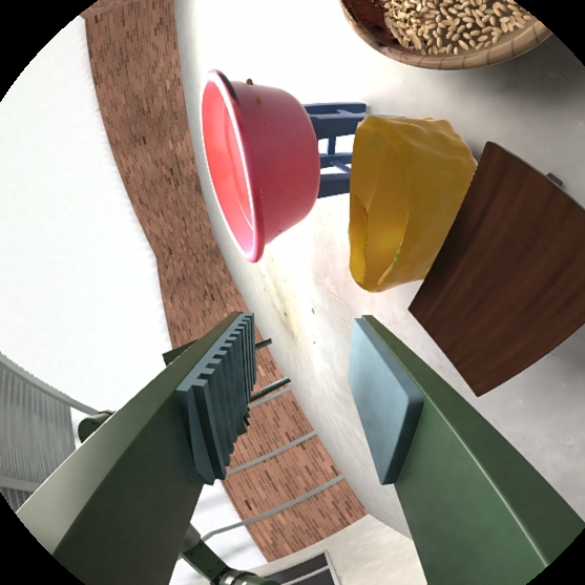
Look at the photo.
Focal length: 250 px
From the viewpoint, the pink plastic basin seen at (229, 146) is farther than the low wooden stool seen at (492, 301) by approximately 297 millimeters.
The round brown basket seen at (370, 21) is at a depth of 301 millimeters.
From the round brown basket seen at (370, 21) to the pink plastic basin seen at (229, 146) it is 481 millimeters.
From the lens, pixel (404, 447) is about 34 millimeters away.
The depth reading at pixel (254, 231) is 363 millimeters.
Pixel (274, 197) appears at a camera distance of 354 millimeters.
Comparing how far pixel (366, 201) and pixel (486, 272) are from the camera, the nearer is pixel (486, 272).
